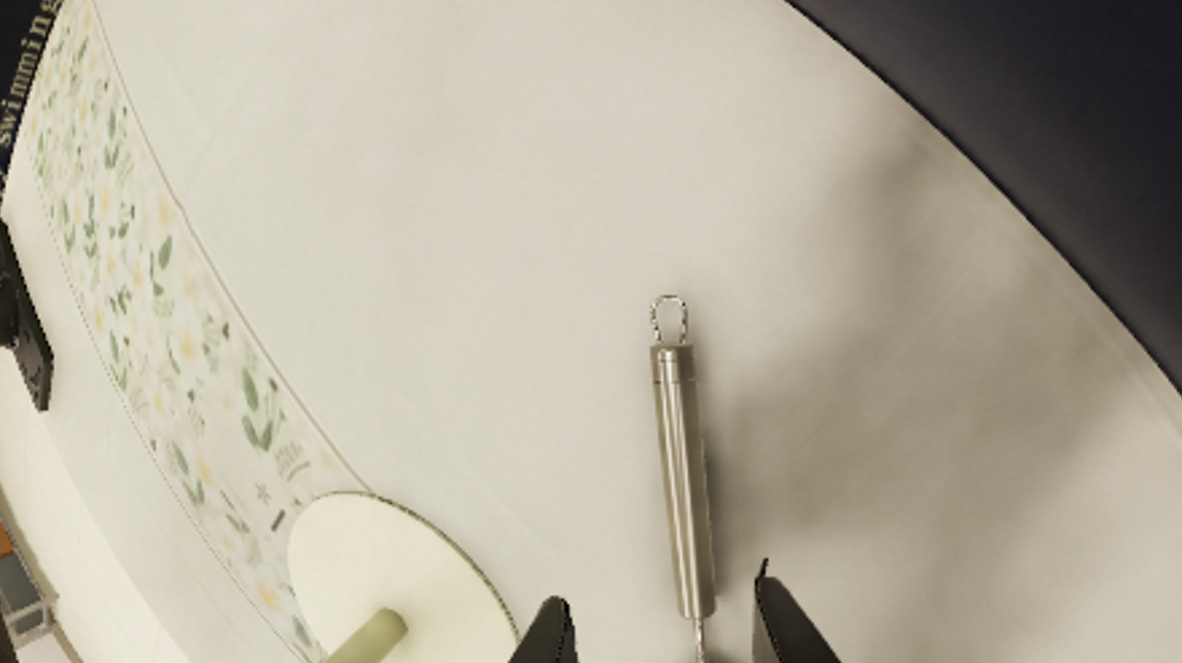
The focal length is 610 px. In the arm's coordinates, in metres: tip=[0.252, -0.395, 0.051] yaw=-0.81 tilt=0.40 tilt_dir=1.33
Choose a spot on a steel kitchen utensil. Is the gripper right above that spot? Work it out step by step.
Steel kitchen utensil: at (672, 401)
Where the gripper would land: (734, 411)
Offset right in the picture ≈ -0.019 m
Offset up in the picture ≈ 0.008 m
Picture right, in the arm's axes = (cos(yaw), sin(yaw)) = (cos(-0.81), sin(-0.81)) = (0.689, -0.724)
Picture up, in the arm's axes = (-sin(yaw), cos(yaw)) = (0.724, 0.689)
Move = offset right × picture right + offset up × picture up = -0.019 × (0.689, -0.724) + 0.008 × (0.724, 0.689) = (-0.007, 0.019) m
New position = tip + move = (0.252, -0.395) + (-0.007, 0.019) = (0.245, -0.376) m
Distance to move = √((-0.007)² + 0.019²) = 0.02025 m
Lined up (within 0.02 m)? 0.02025 ≥ 0.02, so no
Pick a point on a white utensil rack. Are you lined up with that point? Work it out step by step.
White utensil rack: at (398, 589)
Where the gripper would land: (734, 411)
Offset right in the picture ≈ -0.161 m
Offset up in the picture ≈ -0.095 m
Picture right, in the arm's axes = (cos(yaw), sin(yaw)) = (cos(-0.81), sin(-0.81)) = (0.689, -0.724)
Picture up, in the arm's axes = (-sin(yaw), cos(yaw)) = (0.724, 0.689)
Move = offset right × picture right + offset up × picture up = -0.161 × (0.689, -0.724) + (-0.095) × (0.724, 0.689) = (-0.180, 0.051) m
New position = tip + move = (0.252, -0.395) + (-0.180, 0.051) = (0.072, -0.344) m
Distance to move = √((-0.180)² + 0.051²) = 0.187 m
Lined up (within 0.02 m)? 0.187 ≥ 0.02, so no
